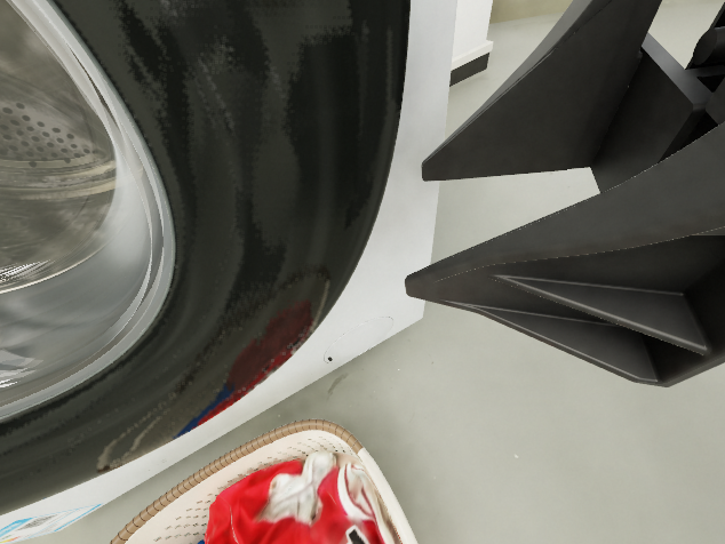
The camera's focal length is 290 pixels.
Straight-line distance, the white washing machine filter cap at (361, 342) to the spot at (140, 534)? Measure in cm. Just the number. 29.9
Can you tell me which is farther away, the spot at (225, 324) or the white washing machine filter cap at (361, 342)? white washing machine filter cap at (361, 342)
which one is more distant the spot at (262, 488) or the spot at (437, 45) spot at (262, 488)
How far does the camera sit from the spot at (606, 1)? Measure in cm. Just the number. 9.8
